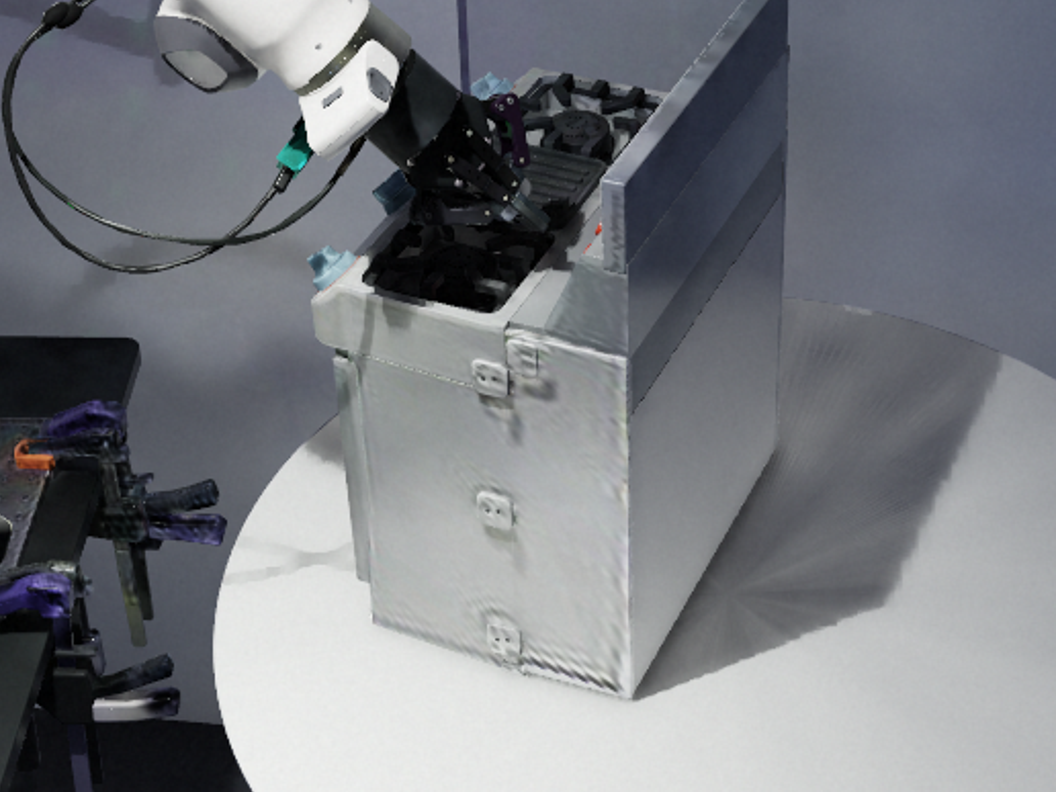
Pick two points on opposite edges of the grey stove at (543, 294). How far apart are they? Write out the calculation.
Actual size ~ 53.3 cm
Endpoints: (532, 672), (551, 72)
Size in the image = sqrt((551 - 532)**2 + (672 - 72)**2) = 600 px
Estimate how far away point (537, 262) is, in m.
1.844
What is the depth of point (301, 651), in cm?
198.9
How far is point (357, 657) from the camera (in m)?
1.980
